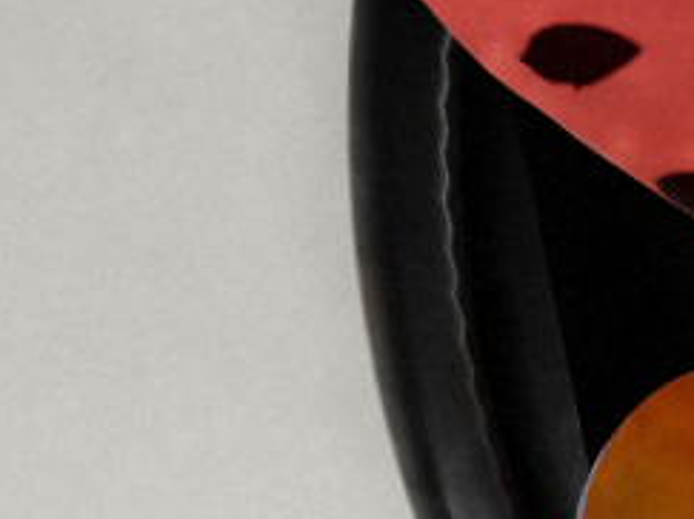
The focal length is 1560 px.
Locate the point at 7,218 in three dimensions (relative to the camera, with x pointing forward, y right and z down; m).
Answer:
(0.258, -0.055, -0.007)

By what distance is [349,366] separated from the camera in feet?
0.744

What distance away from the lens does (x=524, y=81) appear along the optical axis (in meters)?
0.149

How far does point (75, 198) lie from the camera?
9.80 inches

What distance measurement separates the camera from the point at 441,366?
0.586 ft

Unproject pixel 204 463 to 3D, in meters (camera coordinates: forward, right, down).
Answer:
(0.245, -0.022, 0.032)

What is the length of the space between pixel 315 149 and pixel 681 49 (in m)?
0.092

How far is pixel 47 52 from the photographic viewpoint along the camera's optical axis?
0.807 ft

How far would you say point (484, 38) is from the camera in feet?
0.485

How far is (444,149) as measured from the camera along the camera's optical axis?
174 mm

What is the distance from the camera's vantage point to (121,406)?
0.252m

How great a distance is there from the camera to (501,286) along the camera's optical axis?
0.182 metres

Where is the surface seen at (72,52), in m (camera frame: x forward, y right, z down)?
(0.243, -0.042, -0.032)
